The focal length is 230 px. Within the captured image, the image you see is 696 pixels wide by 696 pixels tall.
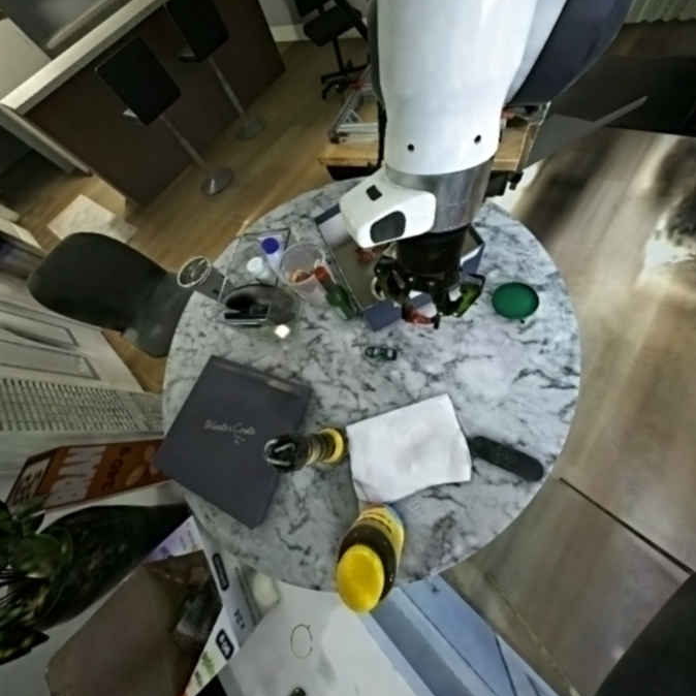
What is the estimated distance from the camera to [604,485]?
86.6cm

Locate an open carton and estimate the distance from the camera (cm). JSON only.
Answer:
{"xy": [170, 641], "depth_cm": 51.8}

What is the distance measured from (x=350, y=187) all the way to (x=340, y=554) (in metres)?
0.911

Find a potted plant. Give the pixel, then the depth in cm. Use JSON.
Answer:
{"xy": [98, 546], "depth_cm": 49.9}

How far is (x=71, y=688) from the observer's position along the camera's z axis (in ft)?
1.343

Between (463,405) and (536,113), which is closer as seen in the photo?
(463,405)

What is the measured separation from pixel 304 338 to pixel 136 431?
1.100 m

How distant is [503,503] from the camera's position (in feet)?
1.269

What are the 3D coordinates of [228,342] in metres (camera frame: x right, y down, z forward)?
(-0.330, -0.025, 0.685)

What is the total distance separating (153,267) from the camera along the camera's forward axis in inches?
51.42

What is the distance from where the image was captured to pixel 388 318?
517mm

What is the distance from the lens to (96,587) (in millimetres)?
492

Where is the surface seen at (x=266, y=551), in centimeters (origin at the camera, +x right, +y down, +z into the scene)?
(-15.0, 38.7, 48.7)

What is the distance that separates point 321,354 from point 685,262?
1787 millimetres

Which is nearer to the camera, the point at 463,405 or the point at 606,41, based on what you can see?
the point at 606,41

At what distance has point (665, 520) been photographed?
78.9 centimetres

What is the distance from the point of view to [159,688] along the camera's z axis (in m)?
0.468

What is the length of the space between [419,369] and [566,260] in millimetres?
1328
